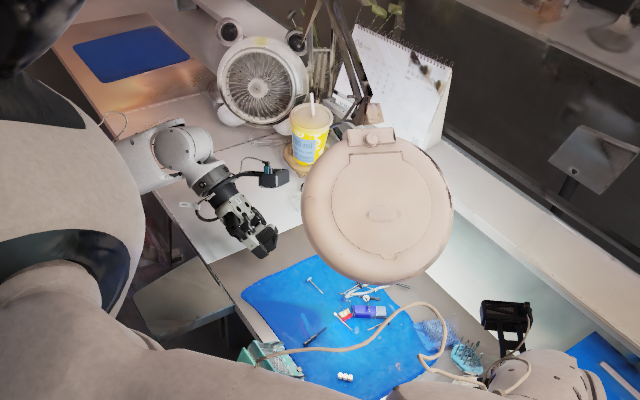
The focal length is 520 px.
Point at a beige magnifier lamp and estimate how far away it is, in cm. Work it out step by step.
Position in the image: (399, 198)
Edge pixels: (322, 154), (432, 264)
Size in the image = √((432 − 322)² + (264 − 154)²) = 156 px
True size ≈ 22.4 cm
Depth = focal length × true size ÷ size in the image = 520 × 22.4 ÷ 156 = 74.7 cm
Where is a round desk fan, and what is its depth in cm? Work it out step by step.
Position in the image: (250, 73)
Edge pixels: (252, 126), (265, 36)
Size in the image = √((265 − 252)² + (126 − 36)²) = 91 px
True size ≈ 23.1 cm
Depth = focal length × true size ÷ size in the image = 520 × 23.1 ÷ 91 = 132.0 cm
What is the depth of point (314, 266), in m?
1.049
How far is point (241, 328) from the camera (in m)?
1.797
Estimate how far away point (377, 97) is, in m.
1.182
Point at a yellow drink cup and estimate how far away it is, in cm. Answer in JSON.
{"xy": [313, 126], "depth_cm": 117.4}
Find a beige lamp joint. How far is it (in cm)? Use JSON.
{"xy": [377, 114], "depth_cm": 80.3}
